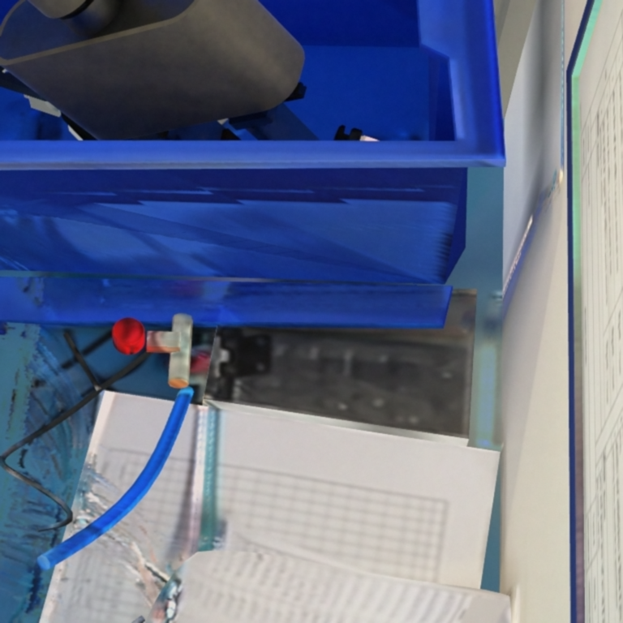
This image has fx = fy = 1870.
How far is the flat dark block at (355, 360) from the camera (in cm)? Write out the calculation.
Actual size ~ 15.1 cm
Endpoints: (211, 353), (472, 367)
Size in pixels = sqrt((472 - 211)**2 + (367 - 353)**2) = 261 px
Depth = focal length * actual size / size in pixels = 1870 * 15.1 / 261 = 108.2 cm
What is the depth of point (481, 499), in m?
1.043
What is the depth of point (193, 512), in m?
1.027
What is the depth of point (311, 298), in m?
1.081
